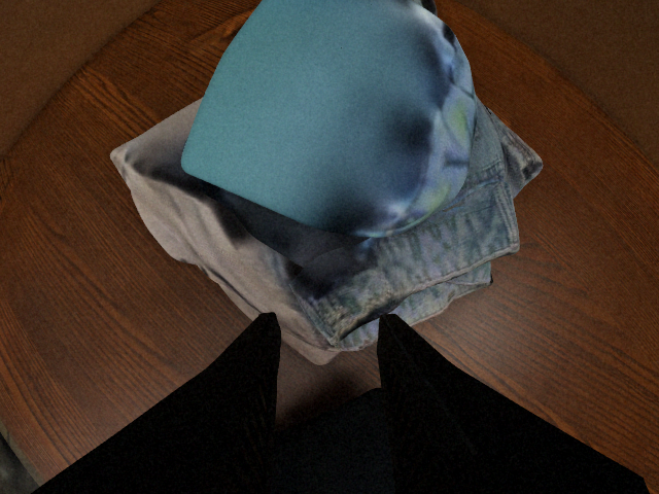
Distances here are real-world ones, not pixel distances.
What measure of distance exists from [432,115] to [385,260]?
91 millimetres

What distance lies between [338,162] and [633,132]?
1.421 ft

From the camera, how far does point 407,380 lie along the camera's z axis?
6.8 cm

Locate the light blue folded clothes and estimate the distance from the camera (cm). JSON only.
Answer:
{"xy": [325, 140], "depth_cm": 17.5}

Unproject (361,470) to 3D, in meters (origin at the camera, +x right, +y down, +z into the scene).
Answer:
(0.021, 0.146, 0.181)

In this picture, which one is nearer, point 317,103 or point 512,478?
point 512,478

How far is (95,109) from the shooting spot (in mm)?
299

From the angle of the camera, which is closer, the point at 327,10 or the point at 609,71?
the point at 327,10

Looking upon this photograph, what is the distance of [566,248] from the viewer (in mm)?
270

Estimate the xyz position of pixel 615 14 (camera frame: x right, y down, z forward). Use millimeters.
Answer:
(313, -254, 199)

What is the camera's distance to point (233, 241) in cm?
19.7

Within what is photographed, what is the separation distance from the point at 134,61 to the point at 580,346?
59.0cm

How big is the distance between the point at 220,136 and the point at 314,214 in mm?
78

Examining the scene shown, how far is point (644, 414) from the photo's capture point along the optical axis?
9.08 inches

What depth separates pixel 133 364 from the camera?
246mm

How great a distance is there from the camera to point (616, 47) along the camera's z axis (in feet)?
0.75

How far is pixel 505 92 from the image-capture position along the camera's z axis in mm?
305

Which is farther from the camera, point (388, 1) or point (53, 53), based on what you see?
point (53, 53)
